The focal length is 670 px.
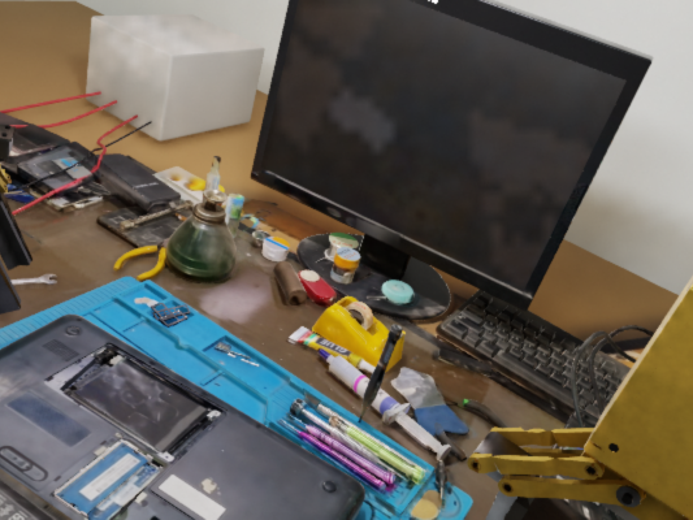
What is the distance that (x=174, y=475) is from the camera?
522 mm

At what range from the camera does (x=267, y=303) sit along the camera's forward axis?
2.665ft

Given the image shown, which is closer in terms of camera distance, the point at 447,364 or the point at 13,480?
the point at 13,480

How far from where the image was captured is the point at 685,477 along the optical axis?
0.281 meters

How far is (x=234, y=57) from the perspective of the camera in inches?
46.31

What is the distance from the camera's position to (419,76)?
0.770m

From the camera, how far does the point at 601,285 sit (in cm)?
112.1

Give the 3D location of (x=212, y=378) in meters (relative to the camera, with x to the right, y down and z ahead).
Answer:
(-0.134, 0.119, 0.669)

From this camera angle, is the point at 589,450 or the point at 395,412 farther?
the point at 395,412

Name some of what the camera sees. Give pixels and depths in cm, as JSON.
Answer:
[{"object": "white power supply", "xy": [219, 83], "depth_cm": 117.4}, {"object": "green precision screwdriver", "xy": [412, 469], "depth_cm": 62.1}, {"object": "dark green bottle", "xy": [212, 255], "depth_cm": 79.6}]

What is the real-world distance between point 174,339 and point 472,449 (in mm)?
330

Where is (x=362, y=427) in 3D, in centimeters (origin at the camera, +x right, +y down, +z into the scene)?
(1.5, 16.6, 66.5)

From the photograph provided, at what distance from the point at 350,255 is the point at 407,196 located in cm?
10.8

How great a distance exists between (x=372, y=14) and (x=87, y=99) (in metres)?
0.639

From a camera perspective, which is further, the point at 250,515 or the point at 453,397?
the point at 453,397

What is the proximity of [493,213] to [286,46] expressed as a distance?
12.85 inches

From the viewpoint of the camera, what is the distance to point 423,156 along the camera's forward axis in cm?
80.3

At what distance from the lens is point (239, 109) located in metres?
1.261
